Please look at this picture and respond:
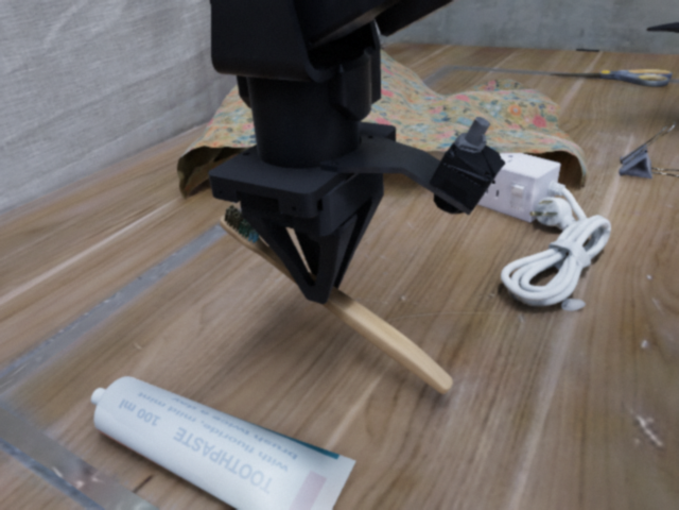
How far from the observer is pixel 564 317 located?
417 mm

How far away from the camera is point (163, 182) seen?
0.690 metres

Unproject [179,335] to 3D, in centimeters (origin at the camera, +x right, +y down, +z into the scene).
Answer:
(-12.7, 6.4, 42.5)

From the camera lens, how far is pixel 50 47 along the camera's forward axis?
2.086ft

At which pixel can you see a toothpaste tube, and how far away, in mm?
[267, 464], 301 mm

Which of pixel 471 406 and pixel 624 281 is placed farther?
pixel 624 281

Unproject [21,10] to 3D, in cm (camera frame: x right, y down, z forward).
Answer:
(-35.5, -27.4, 59.6)

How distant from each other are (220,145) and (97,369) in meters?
0.295

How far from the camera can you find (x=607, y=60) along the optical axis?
1104mm

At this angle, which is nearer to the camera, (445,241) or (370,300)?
(370,300)

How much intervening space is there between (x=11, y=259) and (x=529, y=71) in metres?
0.955

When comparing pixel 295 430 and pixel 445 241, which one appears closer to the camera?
pixel 295 430

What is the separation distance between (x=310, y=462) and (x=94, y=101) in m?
0.596

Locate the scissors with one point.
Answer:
(654, 78)

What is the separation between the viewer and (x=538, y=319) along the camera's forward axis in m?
0.416

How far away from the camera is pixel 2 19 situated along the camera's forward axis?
581 mm

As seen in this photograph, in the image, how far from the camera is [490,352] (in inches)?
15.28

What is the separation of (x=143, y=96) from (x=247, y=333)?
502 mm

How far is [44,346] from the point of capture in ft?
1.384
